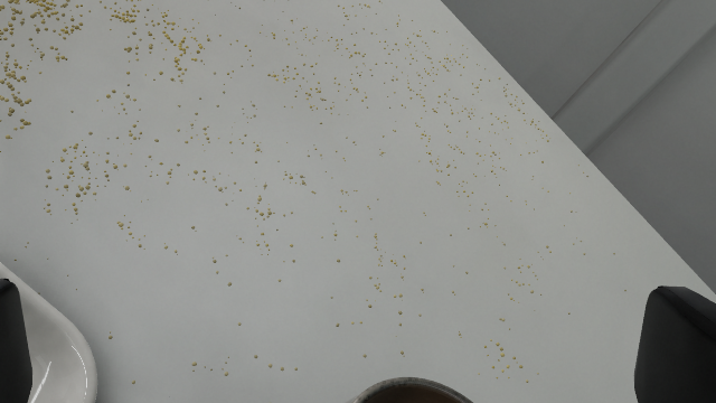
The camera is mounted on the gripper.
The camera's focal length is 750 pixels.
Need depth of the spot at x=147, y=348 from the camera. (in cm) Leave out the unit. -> 27.8
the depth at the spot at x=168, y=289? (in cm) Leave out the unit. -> 29.9
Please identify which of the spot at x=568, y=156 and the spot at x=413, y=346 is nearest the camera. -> spot at x=413, y=346
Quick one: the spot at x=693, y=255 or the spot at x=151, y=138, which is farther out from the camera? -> spot at x=693, y=255
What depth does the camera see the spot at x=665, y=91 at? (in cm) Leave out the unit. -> 91.2
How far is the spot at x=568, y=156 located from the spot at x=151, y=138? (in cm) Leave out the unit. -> 30.5
